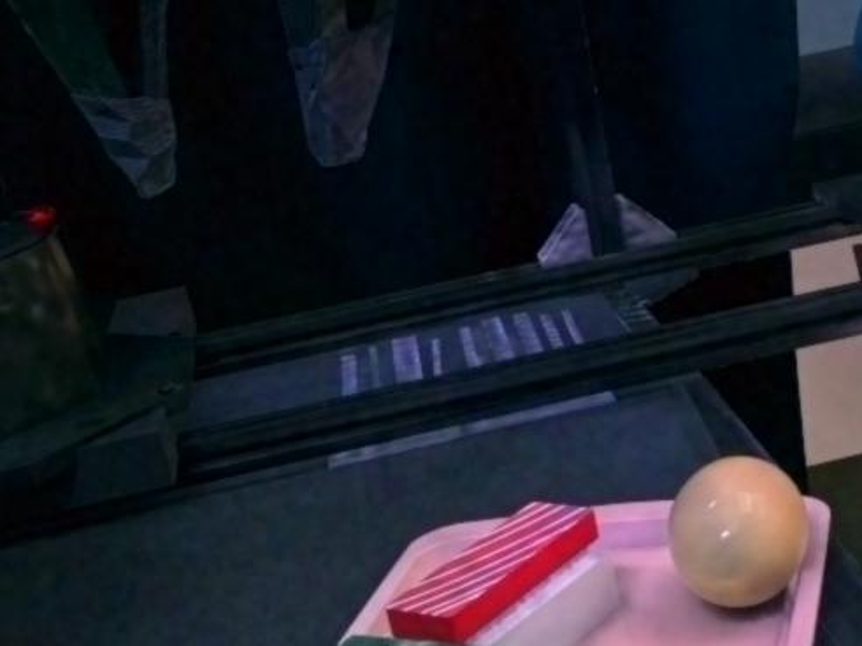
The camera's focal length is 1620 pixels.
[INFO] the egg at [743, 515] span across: 4.4 cm.
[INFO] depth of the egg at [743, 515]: 48.2 cm.
